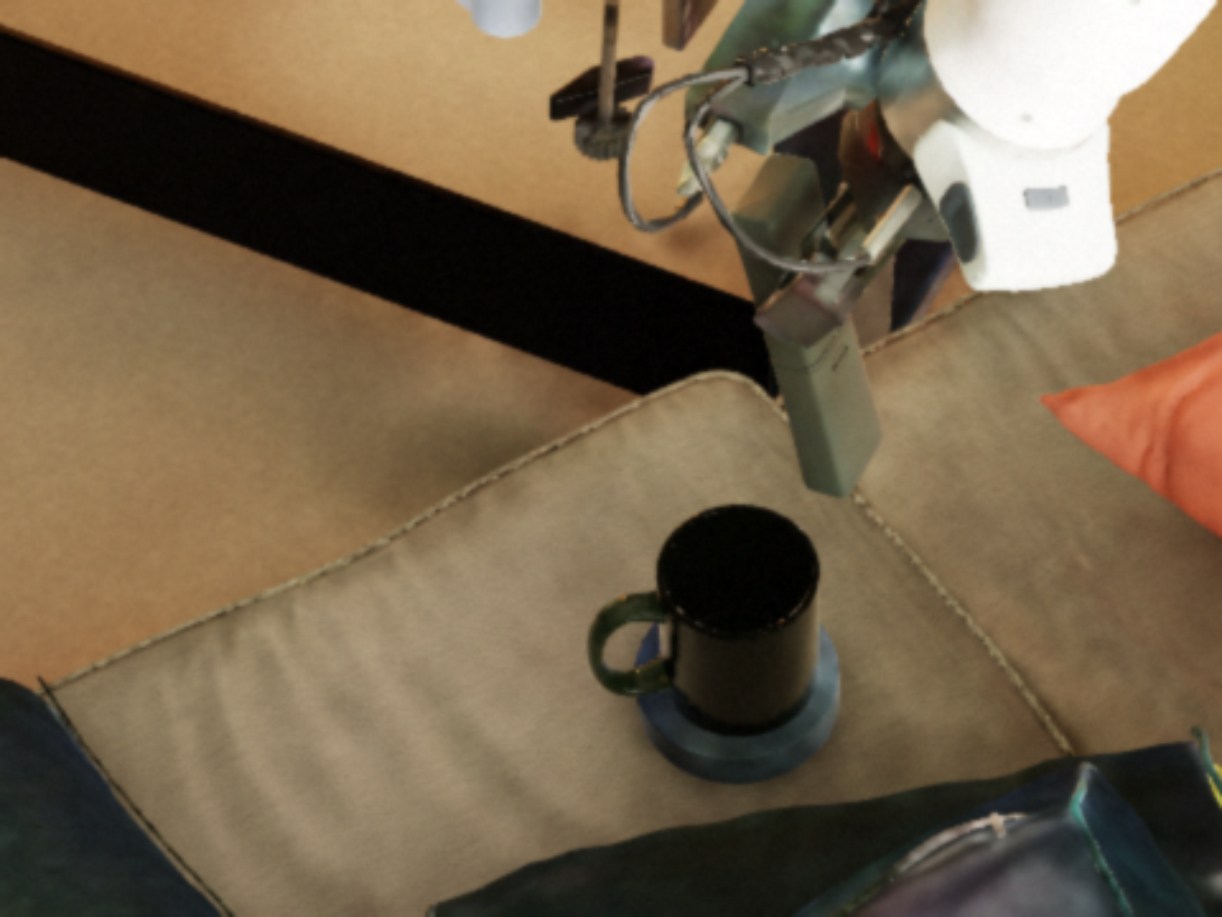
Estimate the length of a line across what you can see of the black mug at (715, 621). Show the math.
Physical size ≈ 11.9 cm
Edge pixels: (679, 712), (763, 506)
Size in pixels = √((763 − 679)² + (712 − 506)²) = 222 px
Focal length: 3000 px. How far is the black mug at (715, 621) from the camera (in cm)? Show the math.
Depth = focal length × physical size / size in pixels = 3000 × 11.9 / 222 = 160.8 cm
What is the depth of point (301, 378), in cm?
231.0
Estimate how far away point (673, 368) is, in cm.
224.8
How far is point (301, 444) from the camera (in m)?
2.270
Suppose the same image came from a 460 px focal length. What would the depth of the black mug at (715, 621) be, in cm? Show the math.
Depth = focal length × physical size / size in pixels = 460 × 11.9 / 222 = 24.7 cm
